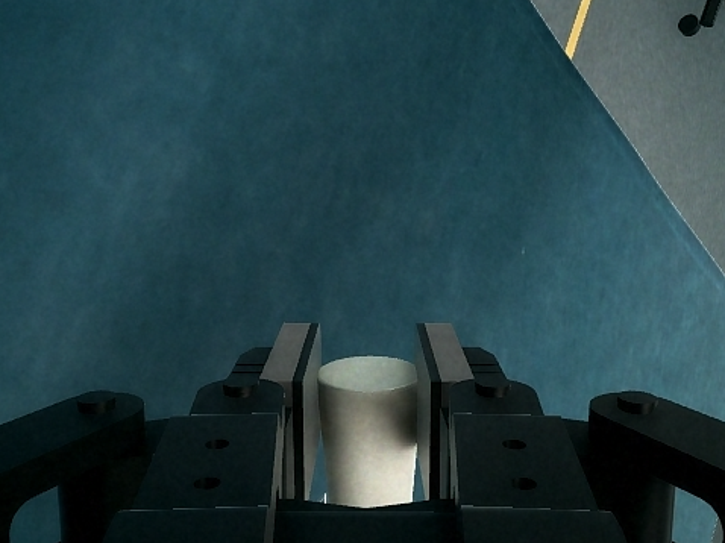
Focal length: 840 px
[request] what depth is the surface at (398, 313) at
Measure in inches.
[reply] 15 in.
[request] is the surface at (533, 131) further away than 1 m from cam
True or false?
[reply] False.
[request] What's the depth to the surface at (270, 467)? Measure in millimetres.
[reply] 81 mm.
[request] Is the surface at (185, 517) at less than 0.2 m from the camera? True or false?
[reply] True.
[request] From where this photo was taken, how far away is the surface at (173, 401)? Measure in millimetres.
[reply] 304 mm.
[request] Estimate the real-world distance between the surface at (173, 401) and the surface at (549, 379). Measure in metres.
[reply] 0.28 m.
